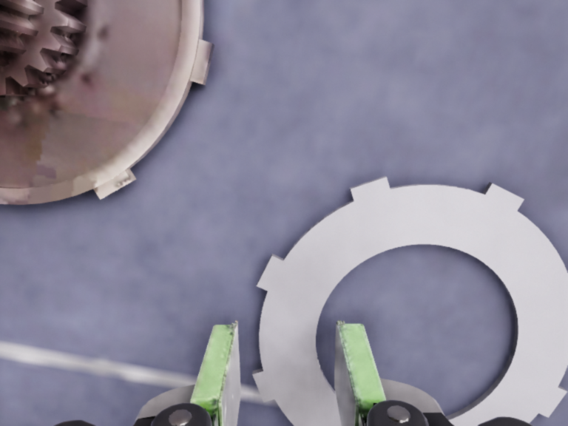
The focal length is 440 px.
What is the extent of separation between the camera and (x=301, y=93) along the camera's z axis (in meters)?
0.125

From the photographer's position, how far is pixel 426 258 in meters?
0.136

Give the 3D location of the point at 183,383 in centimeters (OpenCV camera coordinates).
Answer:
(-3.3, 5.7, 14.7)

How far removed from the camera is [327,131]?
5.02 inches

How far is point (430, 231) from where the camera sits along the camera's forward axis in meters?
0.132

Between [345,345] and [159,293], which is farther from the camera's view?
[159,293]

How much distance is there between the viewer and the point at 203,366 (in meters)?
0.108

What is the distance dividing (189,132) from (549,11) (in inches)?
4.11

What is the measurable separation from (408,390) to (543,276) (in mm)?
64

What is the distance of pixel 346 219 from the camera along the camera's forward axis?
0.429 ft

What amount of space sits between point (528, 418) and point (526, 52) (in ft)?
0.381

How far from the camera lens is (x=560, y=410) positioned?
14.9cm

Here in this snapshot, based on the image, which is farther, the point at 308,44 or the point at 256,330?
the point at 256,330

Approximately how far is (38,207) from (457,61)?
0.424ft

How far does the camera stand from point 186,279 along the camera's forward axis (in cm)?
13.8

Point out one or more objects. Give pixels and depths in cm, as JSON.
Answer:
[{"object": "single grey clutch ring", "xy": [349, 232], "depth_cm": 13.2}]

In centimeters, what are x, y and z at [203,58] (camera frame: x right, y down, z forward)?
(-2.2, -4.1, 11.8)
